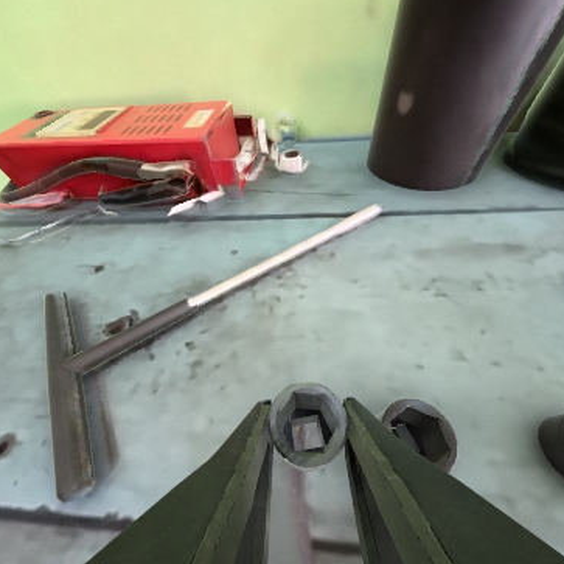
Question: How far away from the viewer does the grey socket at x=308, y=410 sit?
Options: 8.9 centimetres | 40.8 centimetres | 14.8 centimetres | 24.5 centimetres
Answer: 8.9 centimetres

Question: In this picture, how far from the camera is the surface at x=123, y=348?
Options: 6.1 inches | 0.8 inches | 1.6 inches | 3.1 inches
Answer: 6.1 inches

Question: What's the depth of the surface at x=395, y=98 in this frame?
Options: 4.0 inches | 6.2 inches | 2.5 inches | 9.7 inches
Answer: 9.7 inches

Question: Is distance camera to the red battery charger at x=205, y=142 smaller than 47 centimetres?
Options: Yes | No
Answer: Yes

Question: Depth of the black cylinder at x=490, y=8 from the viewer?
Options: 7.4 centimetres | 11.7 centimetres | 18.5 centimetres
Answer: 18.5 centimetres

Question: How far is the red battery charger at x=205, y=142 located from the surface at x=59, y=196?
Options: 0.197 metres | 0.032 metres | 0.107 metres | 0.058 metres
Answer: 0.197 metres

